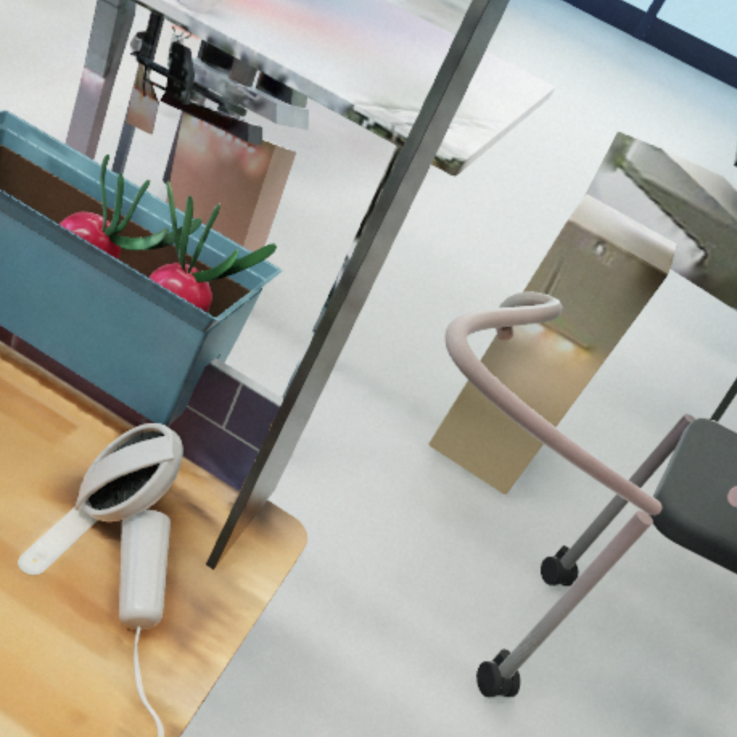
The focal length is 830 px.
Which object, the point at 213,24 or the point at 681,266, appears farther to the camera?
the point at 681,266

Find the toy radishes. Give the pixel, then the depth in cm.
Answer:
[81,224], 57.6 cm

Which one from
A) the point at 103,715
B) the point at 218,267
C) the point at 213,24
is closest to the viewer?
the point at 103,715

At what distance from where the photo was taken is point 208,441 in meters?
0.646

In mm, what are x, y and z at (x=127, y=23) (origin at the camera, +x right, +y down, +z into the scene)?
(-388, -557, 1309)

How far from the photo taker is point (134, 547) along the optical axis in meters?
0.541

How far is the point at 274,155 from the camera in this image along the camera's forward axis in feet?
5.330

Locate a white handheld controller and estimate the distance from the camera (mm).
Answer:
[144,472], 555 mm

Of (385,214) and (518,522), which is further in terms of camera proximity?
(518,522)

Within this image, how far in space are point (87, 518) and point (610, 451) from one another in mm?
1695

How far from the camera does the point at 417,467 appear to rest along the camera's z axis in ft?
5.649

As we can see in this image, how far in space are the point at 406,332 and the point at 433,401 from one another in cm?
26.1

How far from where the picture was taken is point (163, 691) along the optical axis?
509 millimetres

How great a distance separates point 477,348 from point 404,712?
112.7cm

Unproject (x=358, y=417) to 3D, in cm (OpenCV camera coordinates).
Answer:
(-2.3, 10.4, 176.9)

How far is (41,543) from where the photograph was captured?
0.550 metres

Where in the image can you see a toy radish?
(181, 279)

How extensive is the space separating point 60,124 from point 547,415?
5.073 ft

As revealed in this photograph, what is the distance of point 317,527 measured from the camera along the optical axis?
58.15 inches

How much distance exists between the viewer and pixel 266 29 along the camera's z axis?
3.965 ft
